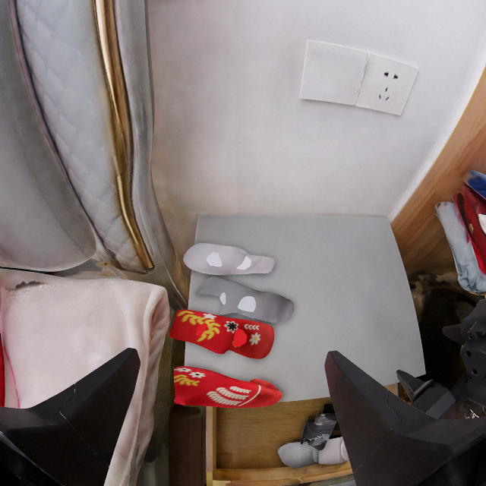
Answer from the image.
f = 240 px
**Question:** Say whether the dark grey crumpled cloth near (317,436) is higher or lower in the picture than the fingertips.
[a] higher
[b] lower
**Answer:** b

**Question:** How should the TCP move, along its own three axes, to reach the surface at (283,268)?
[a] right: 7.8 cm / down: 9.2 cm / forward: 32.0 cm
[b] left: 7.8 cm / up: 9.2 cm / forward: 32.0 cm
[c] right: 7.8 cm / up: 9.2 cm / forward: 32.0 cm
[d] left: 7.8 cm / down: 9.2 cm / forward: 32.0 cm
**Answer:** a

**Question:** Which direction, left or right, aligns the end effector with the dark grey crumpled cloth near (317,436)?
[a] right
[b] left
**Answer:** a

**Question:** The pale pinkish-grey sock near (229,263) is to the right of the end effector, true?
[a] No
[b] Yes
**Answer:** a

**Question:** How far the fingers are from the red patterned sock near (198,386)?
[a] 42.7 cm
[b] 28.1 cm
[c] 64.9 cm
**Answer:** b

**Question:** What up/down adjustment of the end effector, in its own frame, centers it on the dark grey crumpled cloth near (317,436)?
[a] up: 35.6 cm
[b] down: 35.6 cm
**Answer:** b

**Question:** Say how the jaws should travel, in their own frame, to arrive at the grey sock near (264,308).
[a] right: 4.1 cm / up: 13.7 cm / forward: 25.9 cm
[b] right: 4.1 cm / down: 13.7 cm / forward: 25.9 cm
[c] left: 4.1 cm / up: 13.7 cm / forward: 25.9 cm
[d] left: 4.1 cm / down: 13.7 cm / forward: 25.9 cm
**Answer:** b

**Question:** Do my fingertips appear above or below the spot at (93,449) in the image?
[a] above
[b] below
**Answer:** a

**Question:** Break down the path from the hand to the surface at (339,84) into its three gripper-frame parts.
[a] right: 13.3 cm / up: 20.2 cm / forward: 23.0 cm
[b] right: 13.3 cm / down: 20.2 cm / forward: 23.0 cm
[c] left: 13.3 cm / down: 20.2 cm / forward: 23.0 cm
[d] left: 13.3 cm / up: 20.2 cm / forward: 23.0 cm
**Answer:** a

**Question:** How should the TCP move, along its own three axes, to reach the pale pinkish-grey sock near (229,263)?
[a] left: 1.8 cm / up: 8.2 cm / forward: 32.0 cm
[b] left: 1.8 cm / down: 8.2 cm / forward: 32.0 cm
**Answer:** b

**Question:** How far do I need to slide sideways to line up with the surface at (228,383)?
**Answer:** left: 1.6 cm

